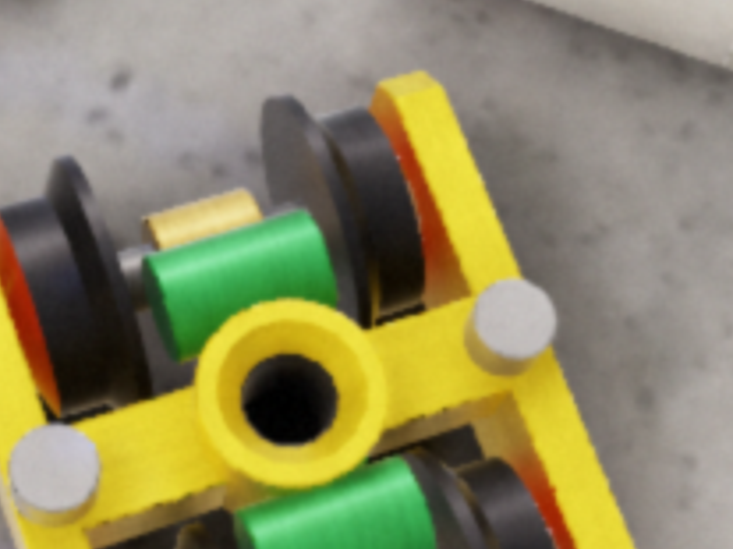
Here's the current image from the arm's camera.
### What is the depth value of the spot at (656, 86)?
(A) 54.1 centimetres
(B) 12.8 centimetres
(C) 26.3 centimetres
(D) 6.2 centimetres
C

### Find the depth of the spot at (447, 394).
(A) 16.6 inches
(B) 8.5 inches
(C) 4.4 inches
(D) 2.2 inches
B

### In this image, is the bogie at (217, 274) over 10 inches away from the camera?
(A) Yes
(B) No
B

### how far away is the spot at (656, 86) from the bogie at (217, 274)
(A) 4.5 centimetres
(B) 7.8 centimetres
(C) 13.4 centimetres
B

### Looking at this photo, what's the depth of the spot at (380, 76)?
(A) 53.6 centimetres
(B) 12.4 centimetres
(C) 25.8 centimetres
C

